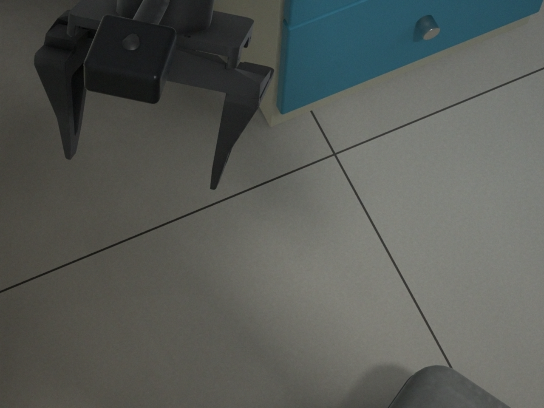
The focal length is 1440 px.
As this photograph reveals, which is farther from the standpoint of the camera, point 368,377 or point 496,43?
point 496,43

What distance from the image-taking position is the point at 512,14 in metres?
1.924

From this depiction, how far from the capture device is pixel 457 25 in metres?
1.878

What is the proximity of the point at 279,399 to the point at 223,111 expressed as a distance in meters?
0.978

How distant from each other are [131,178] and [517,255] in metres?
0.514

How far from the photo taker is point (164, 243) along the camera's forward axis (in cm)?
185.9

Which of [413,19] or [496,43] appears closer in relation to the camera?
[413,19]

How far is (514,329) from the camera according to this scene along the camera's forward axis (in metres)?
1.827

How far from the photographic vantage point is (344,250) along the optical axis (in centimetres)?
186.5

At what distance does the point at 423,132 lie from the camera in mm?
1941

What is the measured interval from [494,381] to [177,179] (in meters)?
0.486

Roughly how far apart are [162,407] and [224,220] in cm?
26.3

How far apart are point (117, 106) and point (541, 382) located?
2.180 feet

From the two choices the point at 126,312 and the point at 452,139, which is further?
the point at 452,139

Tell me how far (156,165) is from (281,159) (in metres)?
0.165

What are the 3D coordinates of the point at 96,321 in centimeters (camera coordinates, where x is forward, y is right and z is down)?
(181.2, -22.1, 14.7)

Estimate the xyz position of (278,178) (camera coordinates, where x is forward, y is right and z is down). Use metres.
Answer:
(1.906, 0.009, -0.034)

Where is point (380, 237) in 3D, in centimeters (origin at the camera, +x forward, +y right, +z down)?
(187.5, 14.1, 4.3)

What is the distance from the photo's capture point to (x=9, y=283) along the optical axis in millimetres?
1828

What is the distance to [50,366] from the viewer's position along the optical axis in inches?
70.24

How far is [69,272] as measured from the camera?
1838 millimetres
